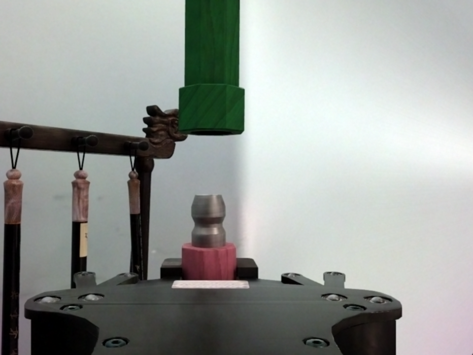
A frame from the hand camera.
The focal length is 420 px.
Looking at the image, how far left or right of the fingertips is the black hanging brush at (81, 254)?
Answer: 0.07 m to the left, approximately.
